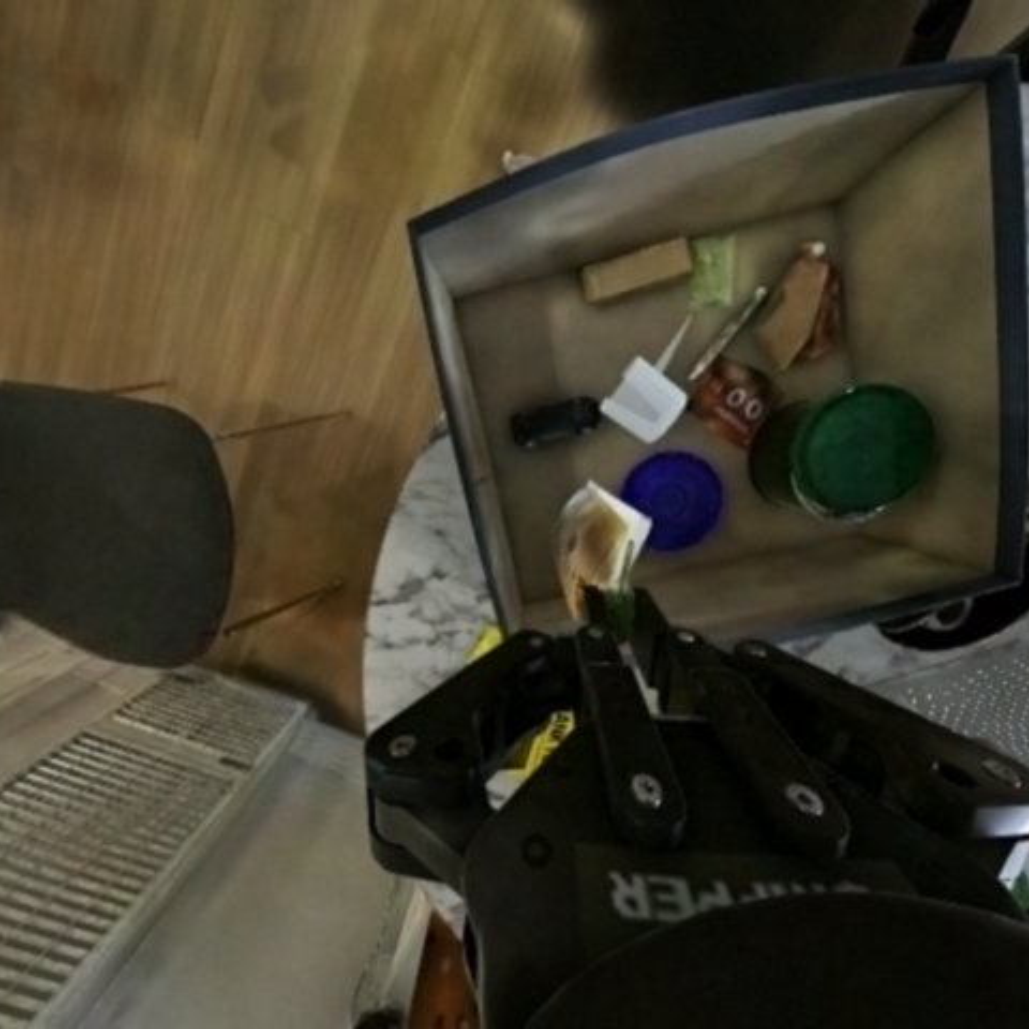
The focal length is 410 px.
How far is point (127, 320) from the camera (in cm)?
100.9
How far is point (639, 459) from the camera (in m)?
0.34
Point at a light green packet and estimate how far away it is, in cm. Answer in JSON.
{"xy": [708, 262], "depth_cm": 30.8}
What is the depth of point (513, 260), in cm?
28.5
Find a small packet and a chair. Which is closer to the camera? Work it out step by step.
Small packet: pixel (618, 537), depth ≈ 17.6 cm
Chair: pixel (99, 502), depth ≈ 62.9 cm
Depths: 17.6 < 62.9
Closer: small packet
